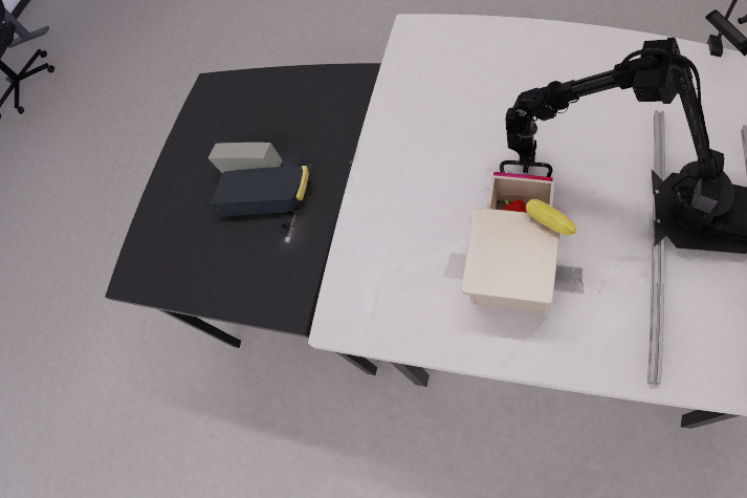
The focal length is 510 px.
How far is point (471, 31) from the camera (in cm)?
111.6
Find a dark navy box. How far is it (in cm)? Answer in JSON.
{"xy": [231, 199], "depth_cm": 109.6}
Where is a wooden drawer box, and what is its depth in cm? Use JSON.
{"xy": [499, 241], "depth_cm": 83.3}
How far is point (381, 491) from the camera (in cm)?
155.2
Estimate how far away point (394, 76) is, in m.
1.110
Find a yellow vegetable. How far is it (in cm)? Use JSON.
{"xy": [556, 220], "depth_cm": 79.3}
